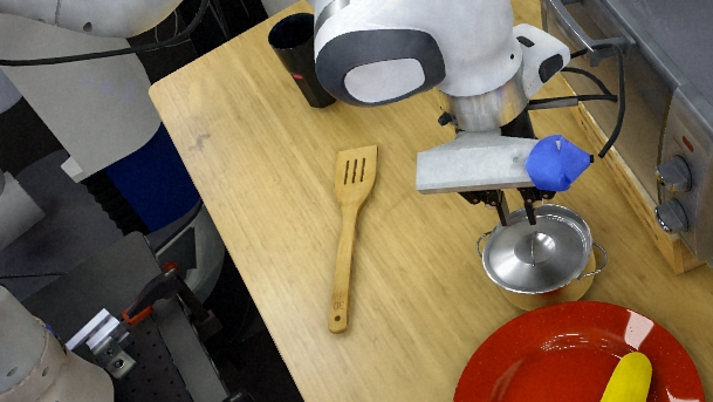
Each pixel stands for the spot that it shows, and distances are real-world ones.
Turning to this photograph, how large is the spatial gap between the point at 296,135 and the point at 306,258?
234 millimetres

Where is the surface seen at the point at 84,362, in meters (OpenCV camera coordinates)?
(-0.344, 0.205, 1.256)

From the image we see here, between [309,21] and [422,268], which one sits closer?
[422,268]

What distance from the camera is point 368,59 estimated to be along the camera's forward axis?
82.5cm

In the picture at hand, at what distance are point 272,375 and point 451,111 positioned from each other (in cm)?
142.1

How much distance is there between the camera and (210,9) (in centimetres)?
238.6

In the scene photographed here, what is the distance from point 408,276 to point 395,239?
0.207 feet

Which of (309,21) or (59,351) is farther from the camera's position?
(309,21)

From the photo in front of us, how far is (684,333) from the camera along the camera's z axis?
1.037 meters

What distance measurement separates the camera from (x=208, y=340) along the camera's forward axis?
2.203 m

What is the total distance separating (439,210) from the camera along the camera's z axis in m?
1.257

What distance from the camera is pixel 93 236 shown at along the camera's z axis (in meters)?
2.174

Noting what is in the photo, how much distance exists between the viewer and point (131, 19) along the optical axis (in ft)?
2.614

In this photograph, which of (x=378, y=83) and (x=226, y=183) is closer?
(x=378, y=83)

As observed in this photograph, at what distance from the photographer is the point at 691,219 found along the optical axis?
0.969 metres

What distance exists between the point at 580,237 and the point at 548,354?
0.447 feet

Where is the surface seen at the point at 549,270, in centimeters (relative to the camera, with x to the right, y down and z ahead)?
(21.1, 7.6, 106.9)

